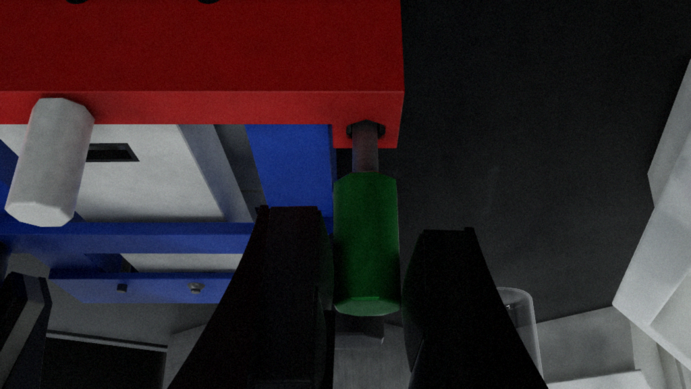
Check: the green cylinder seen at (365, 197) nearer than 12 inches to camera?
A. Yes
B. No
A

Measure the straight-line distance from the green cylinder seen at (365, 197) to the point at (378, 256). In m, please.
0.014 metres

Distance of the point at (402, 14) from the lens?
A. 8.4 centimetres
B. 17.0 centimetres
B

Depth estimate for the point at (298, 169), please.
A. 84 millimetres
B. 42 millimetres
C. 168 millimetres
C

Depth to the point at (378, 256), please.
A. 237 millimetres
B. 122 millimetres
B

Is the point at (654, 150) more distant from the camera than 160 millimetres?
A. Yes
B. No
A

